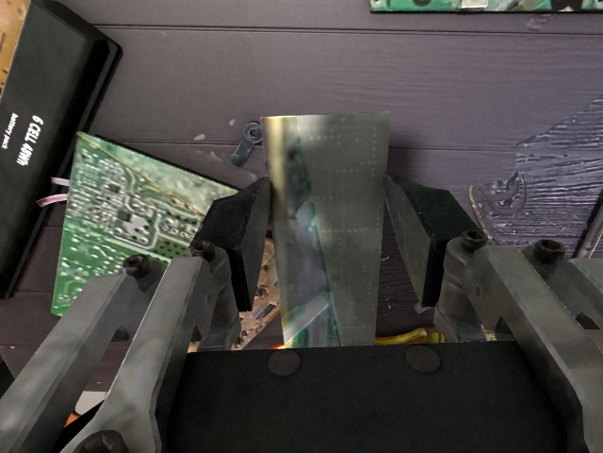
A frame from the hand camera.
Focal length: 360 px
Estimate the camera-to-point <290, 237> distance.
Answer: roughly 14.9cm
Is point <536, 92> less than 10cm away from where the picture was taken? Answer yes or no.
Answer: no
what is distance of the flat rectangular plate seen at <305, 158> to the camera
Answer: roughly 13.1cm
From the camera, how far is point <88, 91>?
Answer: roughly 19.7cm
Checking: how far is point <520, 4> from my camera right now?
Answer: roughly 17.4cm
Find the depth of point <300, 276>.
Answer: roughly 15.9cm
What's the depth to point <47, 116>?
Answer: roughly 18.9cm
